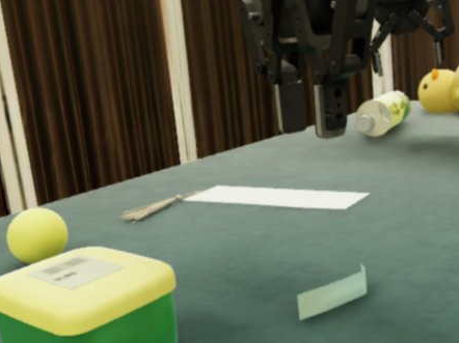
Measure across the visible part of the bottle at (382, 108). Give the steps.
Actual span: about 5.7 cm
Edge pixels: (377, 97), (391, 127)
Apparent span = sqrt((391 - 377)^2 + (127 - 97)^2) = 33 px
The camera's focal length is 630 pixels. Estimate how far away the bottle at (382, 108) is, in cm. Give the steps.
Distance = focal length * actual span / apparent span = 630 * 5.7 / 33 = 108.8 cm
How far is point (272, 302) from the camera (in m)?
0.440
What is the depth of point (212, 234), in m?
0.604
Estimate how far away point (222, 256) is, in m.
0.541
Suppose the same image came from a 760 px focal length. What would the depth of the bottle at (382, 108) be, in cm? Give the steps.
Distance = focal length * actual span / apparent span = 760 * 5.7 / 33 = 131.3 cm
